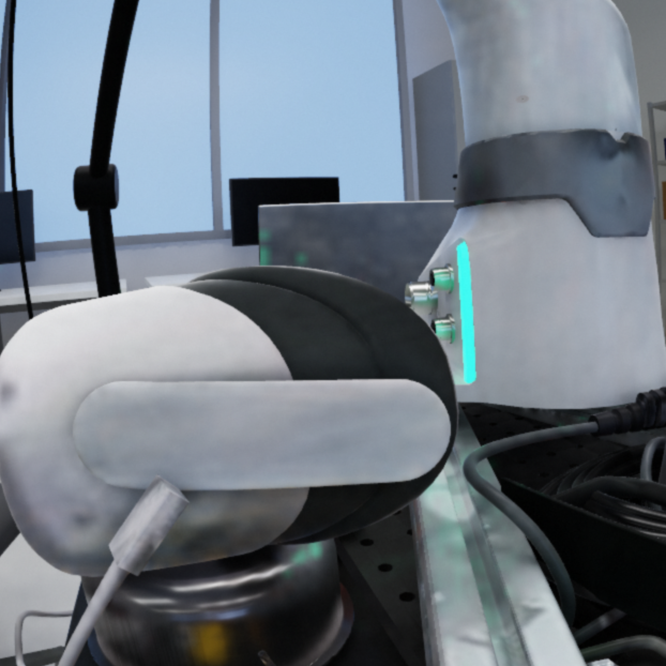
> Let me know the depth of the white headset at pixel x=327, y=447. A rough figure will do. Say it as you would aloud.
Fourteen centimetres.
> Determine the distance from the surface at x=134, y=521 to the white headset at pixel x=327, y=447. A rough figure will do. Say it as you would aloud.
Five centimetres.
> nearer the camera? the surface at x=134, y=521 or the surface at x=612, y=523
The surface at x=134, y=521.
> nearer the camera? the surface at x=180, y=402 or the surface at x=198, y=579
The surface at x=180, y=402.
